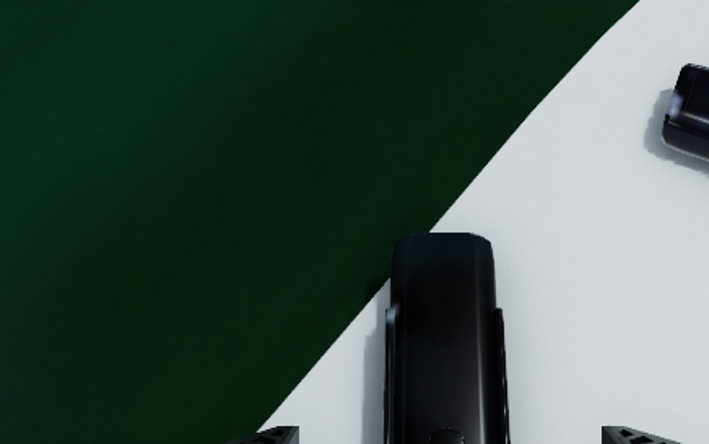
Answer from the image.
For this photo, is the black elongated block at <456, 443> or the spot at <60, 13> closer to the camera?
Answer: the black elongated block at <456, 443>
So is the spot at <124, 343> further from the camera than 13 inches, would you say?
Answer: no
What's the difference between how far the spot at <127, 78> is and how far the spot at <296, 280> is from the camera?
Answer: about 1.6 inches
